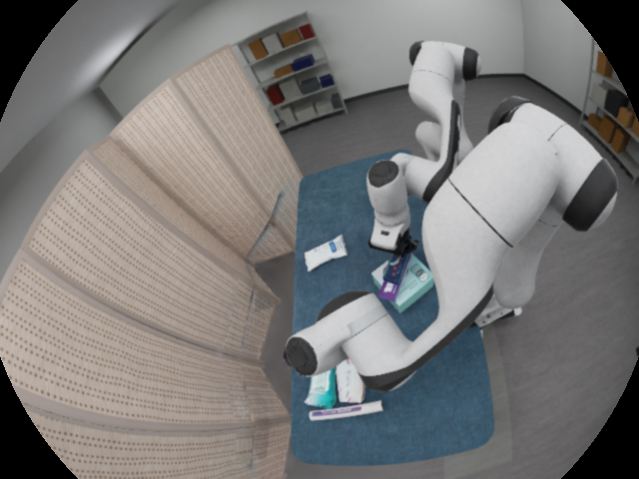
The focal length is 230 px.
Prompt: Is the camera more than 5.6 inches away from pixel [446, 255]? (yes/no)
Response: Yes.

Prompt: How far off is pixel [530, 379] from whoever took this picture?
Response: Roughly 33 inches from the viewpoint.

Prompt: Judge whether the purple toothpaste box located at [388, 287] lies more than 20 inches away from the camera. (yes/no)
Response: Yes.

Prompt: I need the actual distance from the purple toothpaste box located at [388, 287] to the white tissue pack located at [314, 260], not the on-screen one.
Response: It comes to 16 inches.

Prompt: What's the z-distance of pixel [511, 214] from the camera?
Response: I'd estimate 6 inches.

